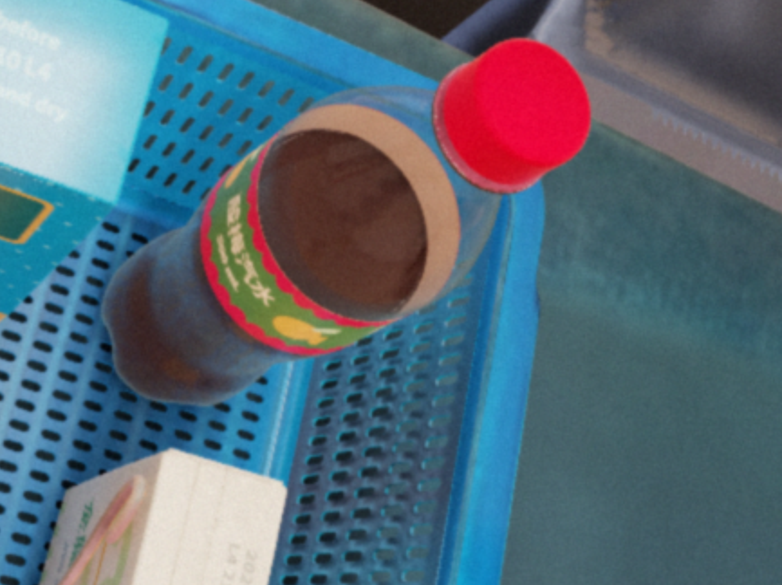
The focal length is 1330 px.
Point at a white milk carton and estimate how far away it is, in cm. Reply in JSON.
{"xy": [161, 571], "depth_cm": 37.0}
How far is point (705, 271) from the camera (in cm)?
62.3
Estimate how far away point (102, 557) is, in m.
0.400
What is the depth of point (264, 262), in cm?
35.7
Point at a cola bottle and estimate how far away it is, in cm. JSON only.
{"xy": [369, 183], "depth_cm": 32.2}
